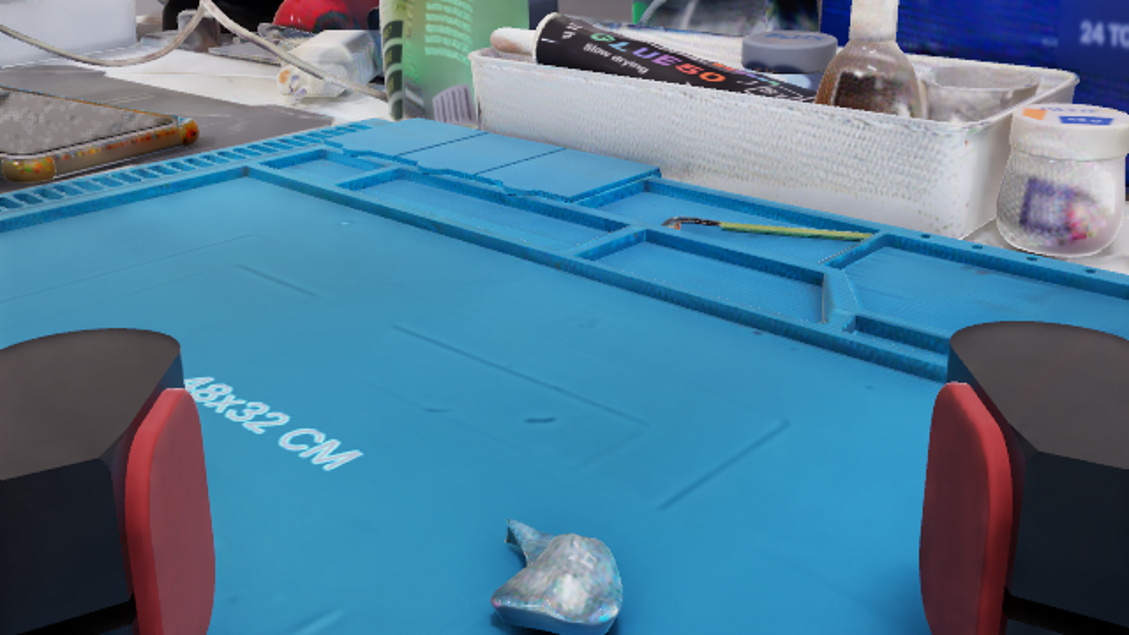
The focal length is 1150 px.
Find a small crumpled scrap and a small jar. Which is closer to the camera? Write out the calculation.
Small crumpled scrap: pixel (591, 595), depth: about 17.6 cm
Small jar: pixel (1046, 210), depth: about 33.7 cm
Comparison: 17.6 < 33.7
Answer: small crumpled scrap
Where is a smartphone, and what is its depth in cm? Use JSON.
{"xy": [85, 122], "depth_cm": 47.1}
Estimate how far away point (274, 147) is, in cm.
46.5
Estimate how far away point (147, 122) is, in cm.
47.0
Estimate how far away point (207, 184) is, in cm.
41.9
